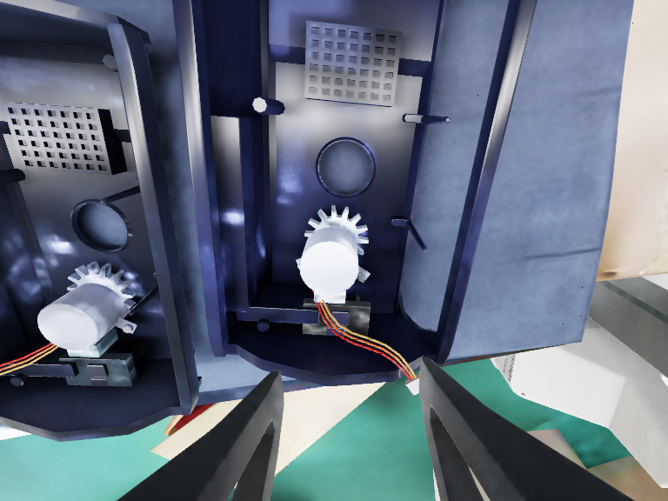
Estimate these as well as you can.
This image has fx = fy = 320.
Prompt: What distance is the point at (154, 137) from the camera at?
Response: 13.0 cm

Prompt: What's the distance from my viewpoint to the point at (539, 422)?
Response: 139.0 cm

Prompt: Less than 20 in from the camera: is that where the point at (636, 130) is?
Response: yes

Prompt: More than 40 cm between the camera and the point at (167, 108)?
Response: no

